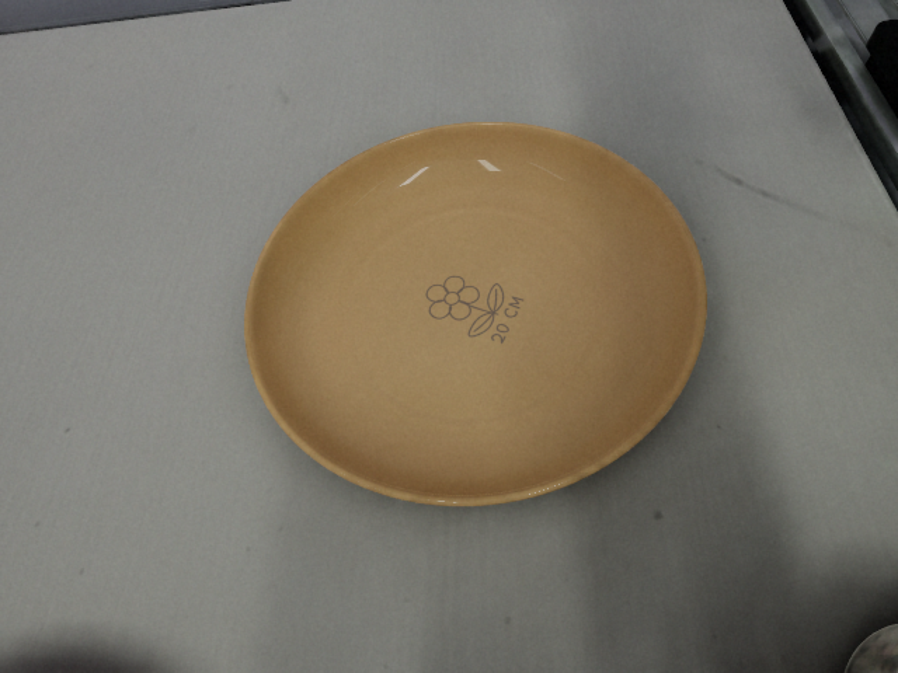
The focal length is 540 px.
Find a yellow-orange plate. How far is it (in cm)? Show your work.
Pixel: (543, 321)
Edge pixels: (244, 314), (706, 314)
Span in pixels = 706 − 244 = 462 px
True span ≈ 19.9 cm
Distance = focal length × true span ÷ span in pixels = 540 × 19.9 ÷ 462 = 23.3 cm
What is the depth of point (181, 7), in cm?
47.2
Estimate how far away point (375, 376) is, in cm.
24.5
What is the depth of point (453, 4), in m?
0.400
